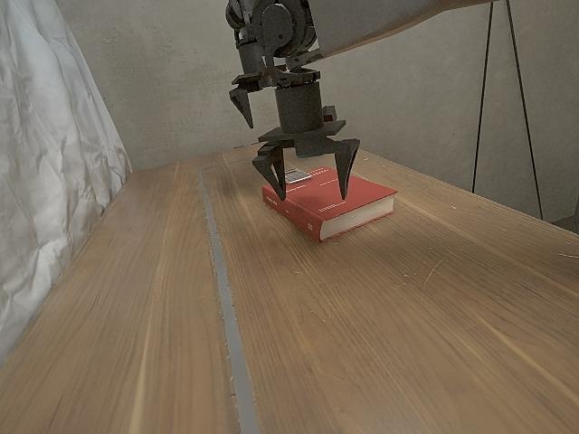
1. Which one is farther, camera-wise: the spot at (453, 388) or the calculator at (298, 176)? Answer in JSON.
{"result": "calculator at (298, 176)"}
2. Estimate depth: the spot at (453, 241). Report lengths in centimeters. Answer in JSON.
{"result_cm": 45.4}
3. What's the depth to the spot at (456, 402)? Report lengths in centimeters. Answer in JSON.
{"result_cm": 25.5}
4. How far into the scene is the spot at (49, 154), counting from the camera? Report lengths in centimeters. Answer in JSON.
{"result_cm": 64.0}
5. Not the pixel distance, the real one: how far is the spot at (293, 322) from the spot at (88, 157)? Report lengths in centimeters. Answer in JSON.
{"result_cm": 80.2}
6. What is the distance between the camera and the spot at (88, 157)? Report lengths in centimeters. Answer in JSON.
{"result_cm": 87.0}
7. Does the gap between the lens and the spot at (412, 130) exceed 200 cm? Answer in JSON.
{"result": false}
8. Find the depth of the spot at (293, 322). Report lengths in centimeters. Answer in JSON.
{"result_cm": 36.5}
